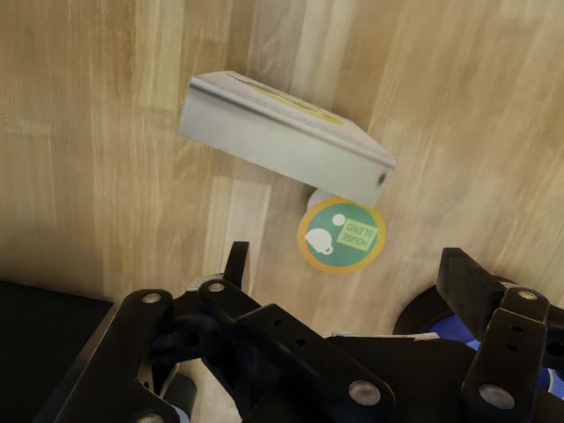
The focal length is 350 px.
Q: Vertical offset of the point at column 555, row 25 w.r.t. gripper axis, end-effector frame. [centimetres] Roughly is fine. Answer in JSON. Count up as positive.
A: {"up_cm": 11}
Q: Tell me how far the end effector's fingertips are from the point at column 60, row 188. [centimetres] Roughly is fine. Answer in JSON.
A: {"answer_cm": 20}
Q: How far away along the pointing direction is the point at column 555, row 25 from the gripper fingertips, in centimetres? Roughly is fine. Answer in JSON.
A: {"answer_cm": 7}
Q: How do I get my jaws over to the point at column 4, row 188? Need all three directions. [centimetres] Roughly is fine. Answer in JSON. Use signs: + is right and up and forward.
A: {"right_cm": -22, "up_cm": 1, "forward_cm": 8}
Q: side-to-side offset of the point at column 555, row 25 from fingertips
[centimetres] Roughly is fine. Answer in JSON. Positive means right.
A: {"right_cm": 13}
